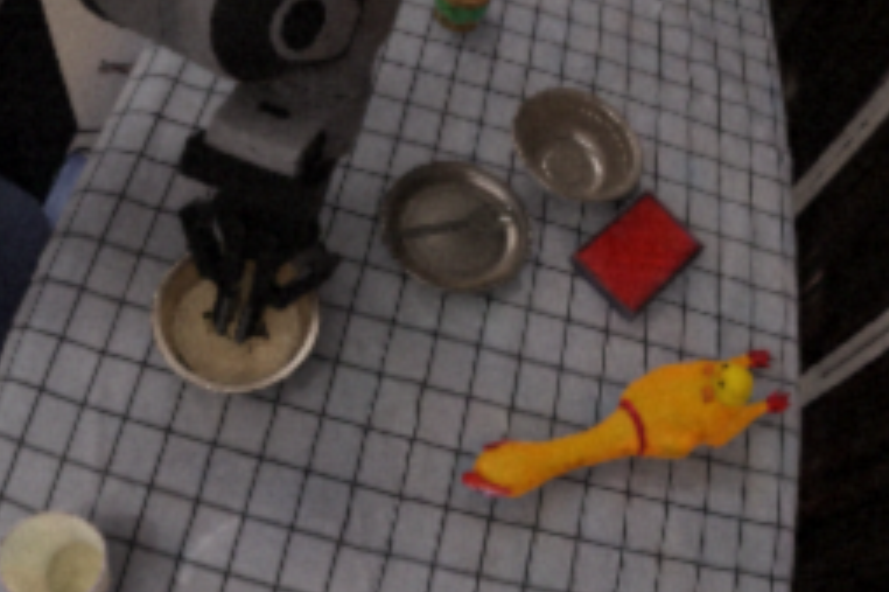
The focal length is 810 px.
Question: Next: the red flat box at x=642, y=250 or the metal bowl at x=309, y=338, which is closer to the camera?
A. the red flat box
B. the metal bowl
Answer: B

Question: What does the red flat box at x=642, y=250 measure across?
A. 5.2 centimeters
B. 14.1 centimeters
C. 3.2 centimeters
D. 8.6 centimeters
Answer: D

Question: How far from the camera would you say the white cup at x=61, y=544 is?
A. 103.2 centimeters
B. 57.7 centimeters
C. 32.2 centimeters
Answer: B

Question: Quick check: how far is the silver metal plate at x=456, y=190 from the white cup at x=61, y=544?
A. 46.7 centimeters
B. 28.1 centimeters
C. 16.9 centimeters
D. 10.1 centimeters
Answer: A

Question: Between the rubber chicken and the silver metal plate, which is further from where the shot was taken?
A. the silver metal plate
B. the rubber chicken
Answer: A

